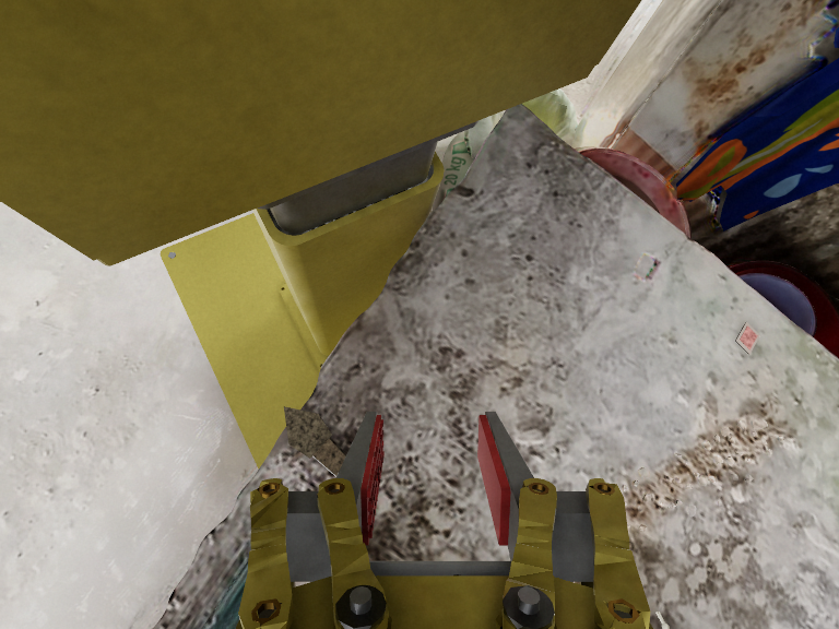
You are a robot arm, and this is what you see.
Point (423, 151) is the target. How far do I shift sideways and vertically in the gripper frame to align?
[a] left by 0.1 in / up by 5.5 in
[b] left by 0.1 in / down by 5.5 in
a
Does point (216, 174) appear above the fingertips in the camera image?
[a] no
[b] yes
b
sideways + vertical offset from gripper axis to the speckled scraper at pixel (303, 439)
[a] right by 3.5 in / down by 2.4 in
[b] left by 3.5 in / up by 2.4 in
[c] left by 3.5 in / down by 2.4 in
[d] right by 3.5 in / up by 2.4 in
c
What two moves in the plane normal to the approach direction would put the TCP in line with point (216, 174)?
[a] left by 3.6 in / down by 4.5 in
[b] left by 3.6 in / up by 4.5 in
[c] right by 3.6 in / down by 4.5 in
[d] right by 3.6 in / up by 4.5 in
b
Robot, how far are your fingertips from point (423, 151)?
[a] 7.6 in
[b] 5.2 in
a
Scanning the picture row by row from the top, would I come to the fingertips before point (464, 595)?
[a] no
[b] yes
b
